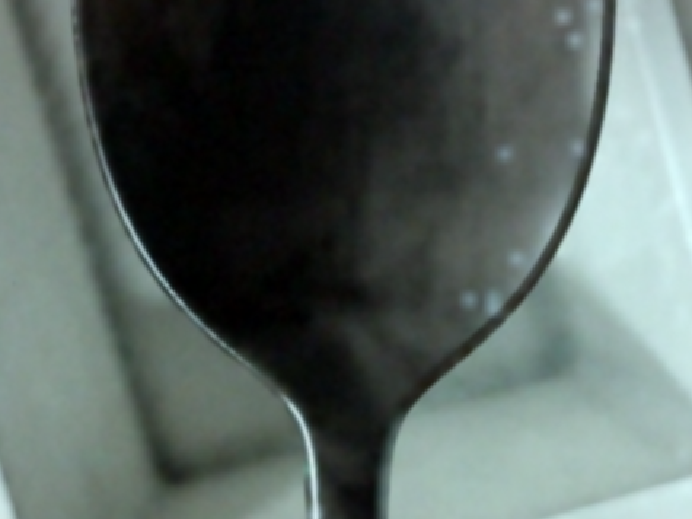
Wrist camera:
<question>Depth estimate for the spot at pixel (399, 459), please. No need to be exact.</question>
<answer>The spot at pixel (399, 459) sits about 18 cm away.</answer>
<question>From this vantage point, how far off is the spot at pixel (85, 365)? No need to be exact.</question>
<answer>Somewhere near 19 cm.</answer>
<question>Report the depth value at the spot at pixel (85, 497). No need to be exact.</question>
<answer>The camera is 17 cm from the spot at pixel (85, 497).</answer>
